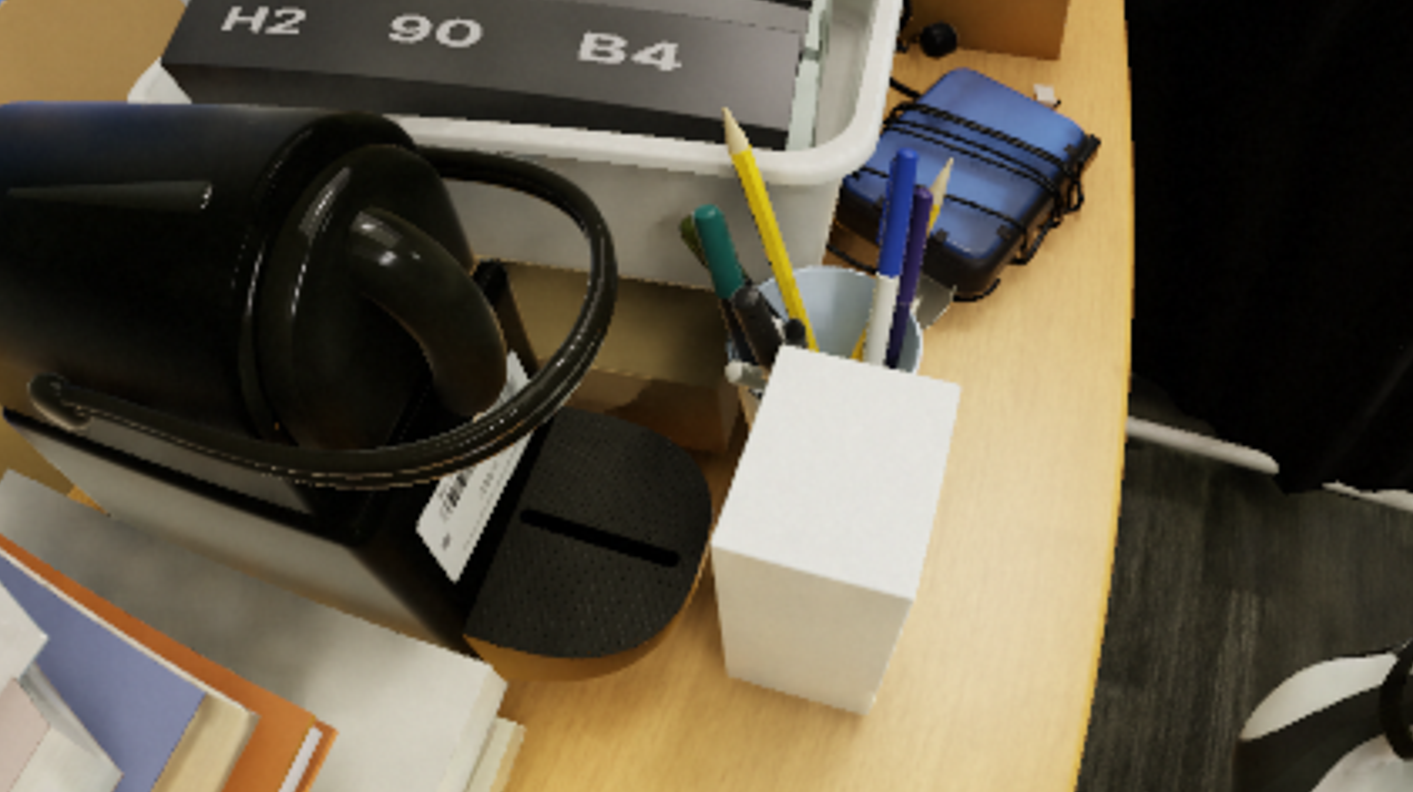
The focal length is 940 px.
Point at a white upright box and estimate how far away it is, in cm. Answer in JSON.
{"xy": [834, 555], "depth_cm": 24.2}
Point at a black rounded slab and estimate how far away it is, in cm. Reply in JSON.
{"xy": [578, 602], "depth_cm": 32.3}
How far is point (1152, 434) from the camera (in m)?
1.37
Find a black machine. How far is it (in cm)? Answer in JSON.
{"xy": [360, 444], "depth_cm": 24.6}
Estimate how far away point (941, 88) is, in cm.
48.0
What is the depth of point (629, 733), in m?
0.34
